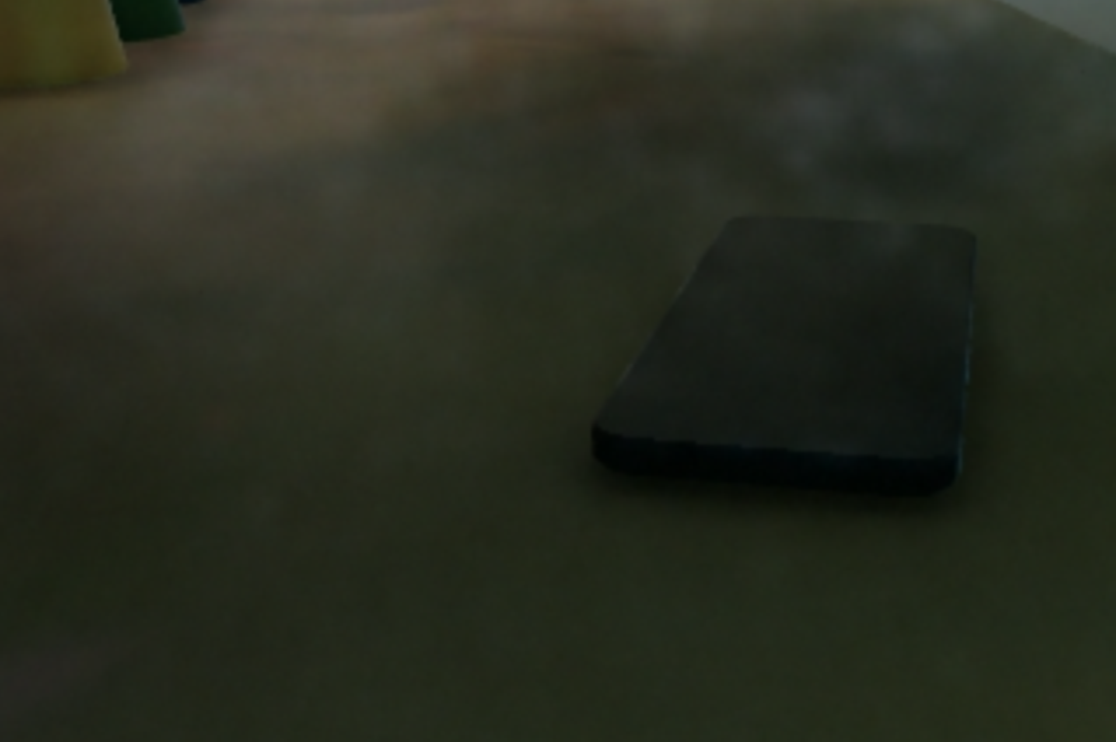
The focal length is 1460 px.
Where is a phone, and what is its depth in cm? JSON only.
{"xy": [886, 302], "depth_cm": 35.7}
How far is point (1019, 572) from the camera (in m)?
0.251
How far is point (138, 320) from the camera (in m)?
0.363
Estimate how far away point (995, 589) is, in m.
0.245
